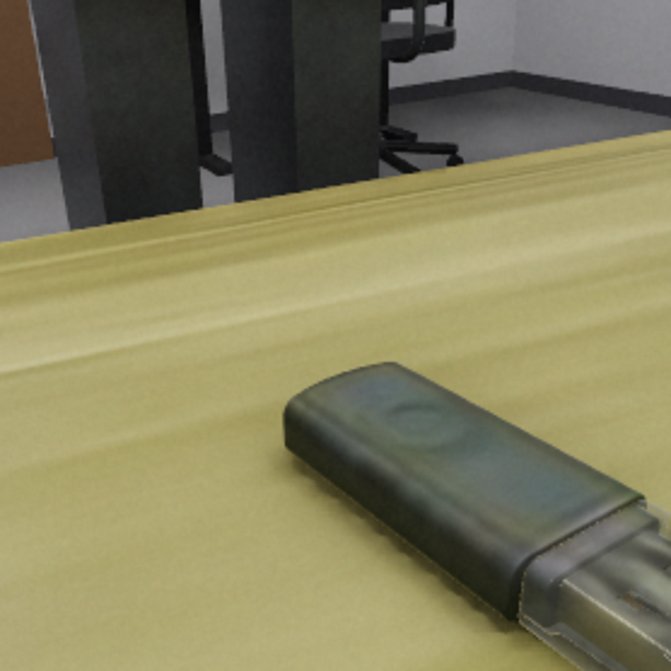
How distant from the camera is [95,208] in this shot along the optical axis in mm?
366

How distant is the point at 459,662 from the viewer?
0.071m

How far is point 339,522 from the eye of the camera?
3.49 inches

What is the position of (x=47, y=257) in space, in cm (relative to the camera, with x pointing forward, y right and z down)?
(16.7, -5.9, -1.6)

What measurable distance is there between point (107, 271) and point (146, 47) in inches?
8.30

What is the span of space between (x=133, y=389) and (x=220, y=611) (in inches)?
1.85

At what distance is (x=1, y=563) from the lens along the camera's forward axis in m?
0.082

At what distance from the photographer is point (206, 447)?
10.2 cm

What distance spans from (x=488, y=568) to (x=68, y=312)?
0.093 metres

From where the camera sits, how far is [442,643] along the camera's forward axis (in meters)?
0.073

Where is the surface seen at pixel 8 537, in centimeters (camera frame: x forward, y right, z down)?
(8.6, -3.6, 2.2)

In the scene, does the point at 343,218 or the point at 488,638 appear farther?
the point at 343,218

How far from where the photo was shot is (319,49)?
380 mm

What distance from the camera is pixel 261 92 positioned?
1.342ft

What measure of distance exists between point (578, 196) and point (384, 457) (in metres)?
0.125
